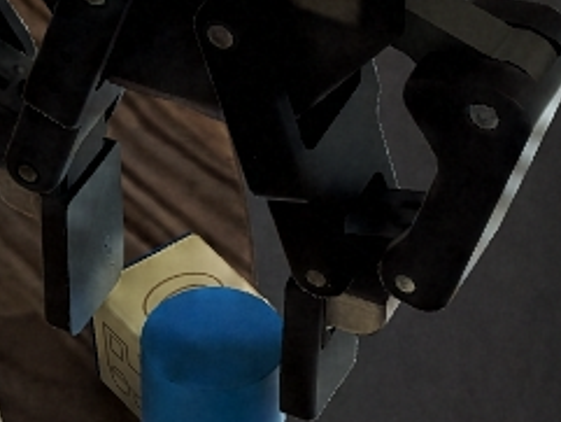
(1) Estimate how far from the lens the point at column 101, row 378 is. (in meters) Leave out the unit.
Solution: 0.731
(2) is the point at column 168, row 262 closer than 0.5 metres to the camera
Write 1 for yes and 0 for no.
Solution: 0
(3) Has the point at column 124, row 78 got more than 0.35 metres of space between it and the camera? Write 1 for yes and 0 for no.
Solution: 1
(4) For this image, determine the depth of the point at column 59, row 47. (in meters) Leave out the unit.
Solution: 0.596
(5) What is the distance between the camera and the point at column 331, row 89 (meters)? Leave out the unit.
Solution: 0.587
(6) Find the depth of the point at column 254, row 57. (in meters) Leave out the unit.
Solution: 0.575
